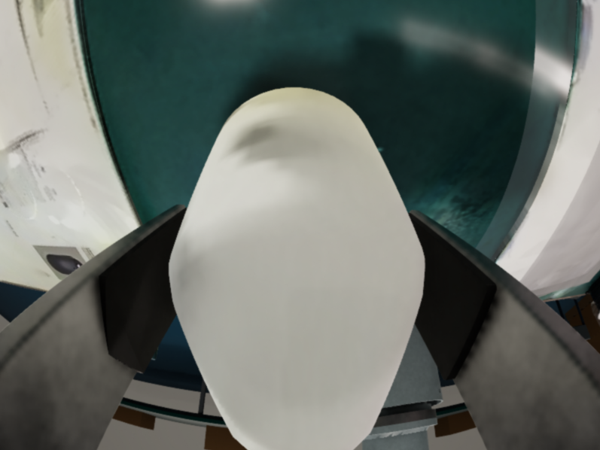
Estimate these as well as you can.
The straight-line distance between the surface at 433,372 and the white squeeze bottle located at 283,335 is 38.2 centimeters.
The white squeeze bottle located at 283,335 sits 4.2 centimeters from the camera.
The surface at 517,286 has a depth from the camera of 4.1 centimeters.
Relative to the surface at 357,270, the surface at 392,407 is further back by 24.5 centimeters.
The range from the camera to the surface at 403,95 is 13.0 centimeters.
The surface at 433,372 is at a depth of 31.2 centimeters.
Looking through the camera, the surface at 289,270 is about 4.5 centimeters away.
